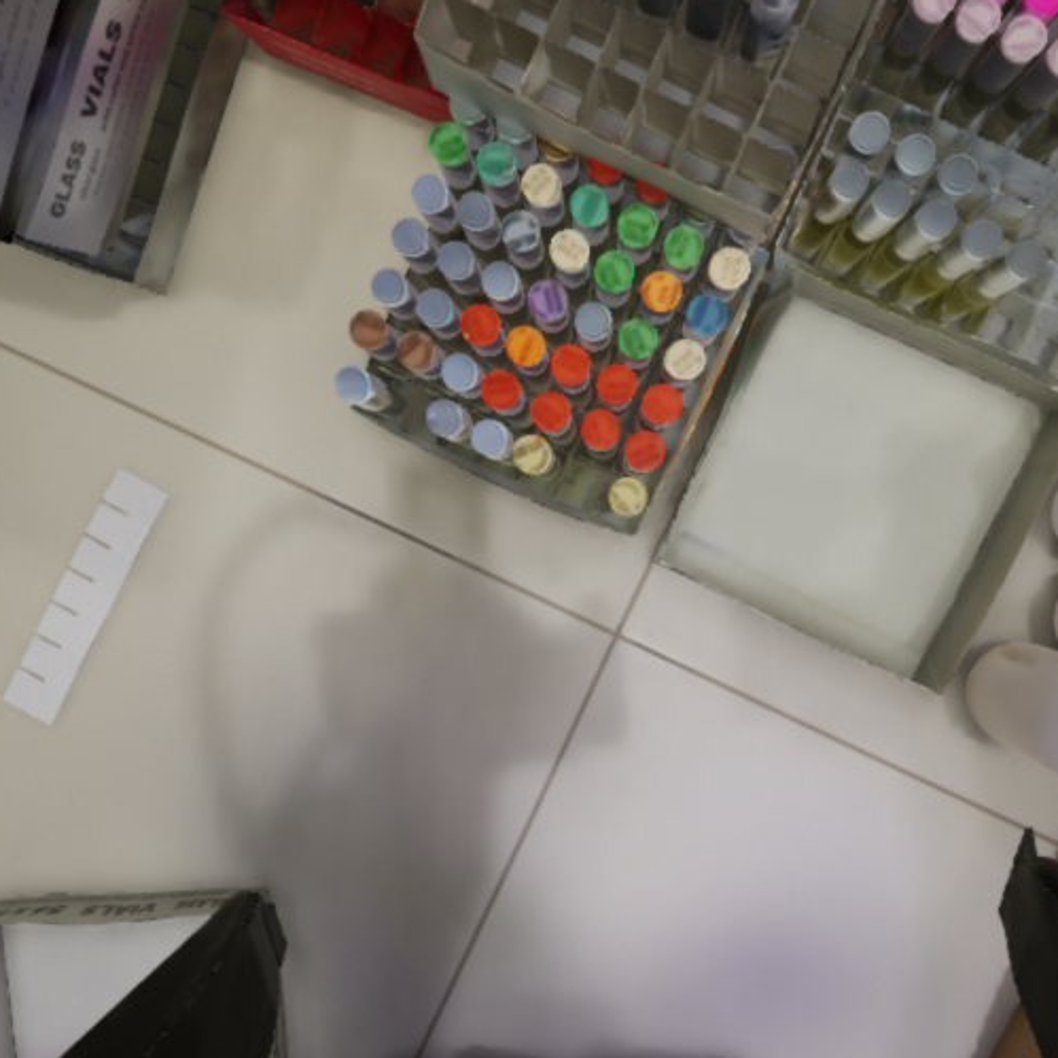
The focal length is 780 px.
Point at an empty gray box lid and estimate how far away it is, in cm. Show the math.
Position in the image: (878, 514)
Edges: (798, 631), (936, 330)
Apparent size = √((936 - 798)² + (631 - 330)²) = 331 px
Physical size ≈ 15.7 cm
Depth = focal length × physical size / apparent size = 780 × 15.7 / 331 = 37.0 cm
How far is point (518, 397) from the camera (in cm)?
32.0
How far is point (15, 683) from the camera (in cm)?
41.1
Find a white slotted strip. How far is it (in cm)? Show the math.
Position in the image: (104, 586)
Edges: (26, 712), (143, 481)
Apparent size = √((143 - 26)² + (712 - 481)²) = 259 px
Physical size ≈ 13.8 cm
Depth = focal length × physical size / apparent size = 780 × 13.8 / 259 = 41.6 cm
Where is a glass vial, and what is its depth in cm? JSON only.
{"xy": [806, 242], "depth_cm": 36.3}
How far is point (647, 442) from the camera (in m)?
0.314
